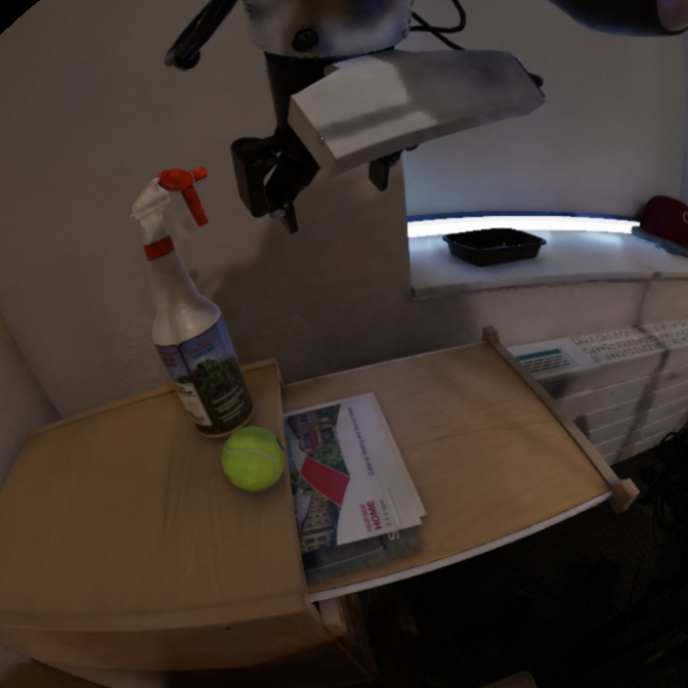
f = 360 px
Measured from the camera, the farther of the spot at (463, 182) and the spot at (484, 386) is the spot at (463, 182).
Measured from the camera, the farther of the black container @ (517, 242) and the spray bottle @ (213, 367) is the black container.
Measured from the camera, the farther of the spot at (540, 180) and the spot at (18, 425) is the spot at (540, 180).
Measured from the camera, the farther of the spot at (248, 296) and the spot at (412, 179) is the spot at (412, 179).
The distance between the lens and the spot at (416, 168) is 0.86 meters.
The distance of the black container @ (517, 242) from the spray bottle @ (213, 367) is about 0.74 meters.
